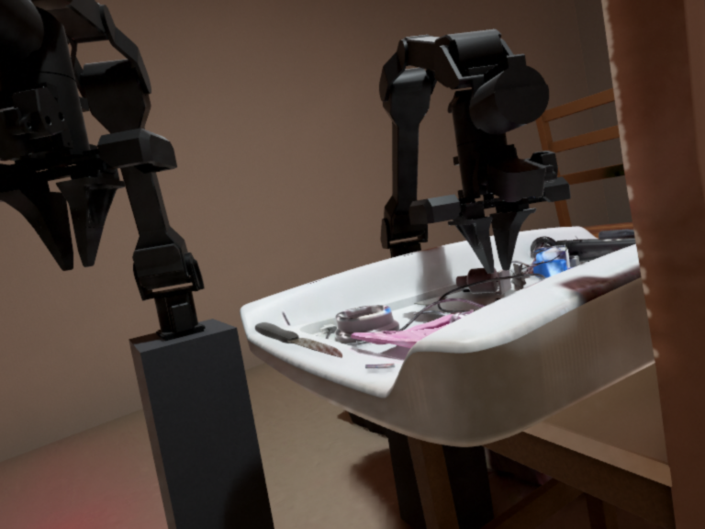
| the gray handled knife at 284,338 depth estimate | 0.490 metres |
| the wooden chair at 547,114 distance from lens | 1.783 metres |
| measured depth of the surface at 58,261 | 0.406 metres |
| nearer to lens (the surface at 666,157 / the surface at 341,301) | the surface at 666,157 |
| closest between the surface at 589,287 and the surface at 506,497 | the surface at 589,287 |
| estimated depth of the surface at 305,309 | 0.623 metres |
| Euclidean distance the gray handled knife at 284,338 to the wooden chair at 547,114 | 1.631 metres |
